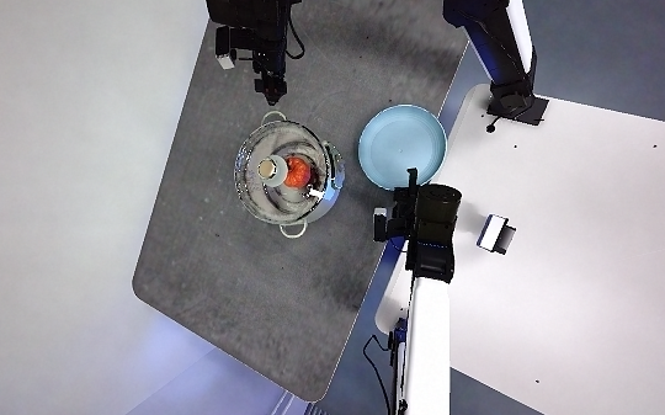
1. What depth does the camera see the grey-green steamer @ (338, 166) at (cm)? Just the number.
56.3
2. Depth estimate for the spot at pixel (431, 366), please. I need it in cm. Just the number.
25.1
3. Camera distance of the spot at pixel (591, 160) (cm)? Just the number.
51.3
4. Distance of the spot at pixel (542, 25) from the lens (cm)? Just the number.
119.1
